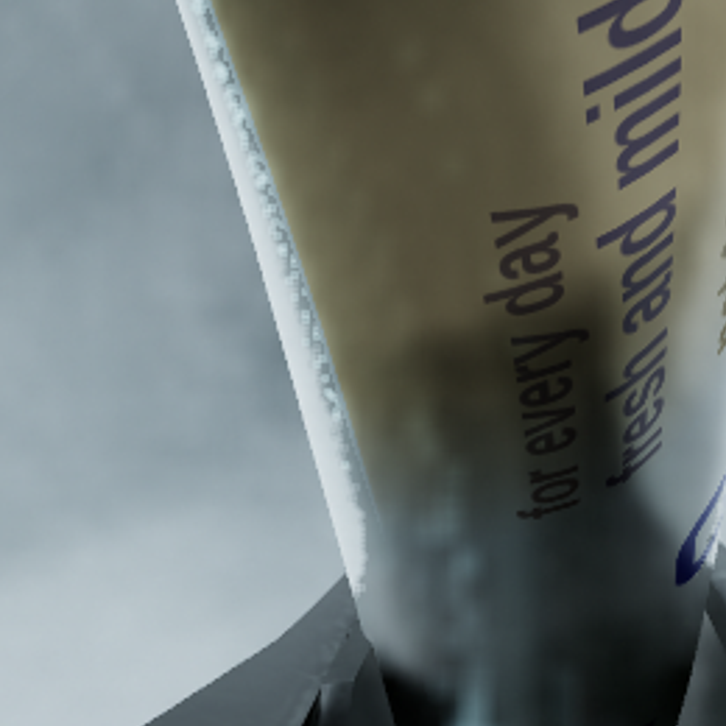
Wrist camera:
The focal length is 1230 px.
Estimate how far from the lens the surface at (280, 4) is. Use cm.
4 cm
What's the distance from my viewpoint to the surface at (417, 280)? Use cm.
5 cm
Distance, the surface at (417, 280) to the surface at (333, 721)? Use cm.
5 cm
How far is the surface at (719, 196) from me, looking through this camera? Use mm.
60 mm
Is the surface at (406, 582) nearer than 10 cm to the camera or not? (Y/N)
Y
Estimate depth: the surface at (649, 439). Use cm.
7 cm
